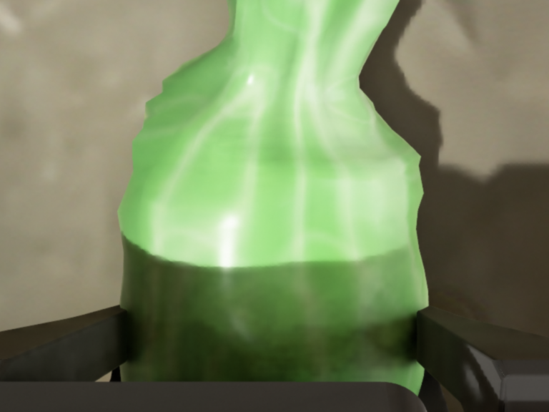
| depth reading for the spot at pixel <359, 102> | 15.1cm |
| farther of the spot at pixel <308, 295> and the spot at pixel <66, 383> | the spot at pixel <308, 295> |
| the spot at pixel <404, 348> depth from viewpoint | 14.5cm |
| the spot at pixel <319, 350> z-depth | 13.6cm |
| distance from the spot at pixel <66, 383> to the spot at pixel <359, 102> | 7.9cm |
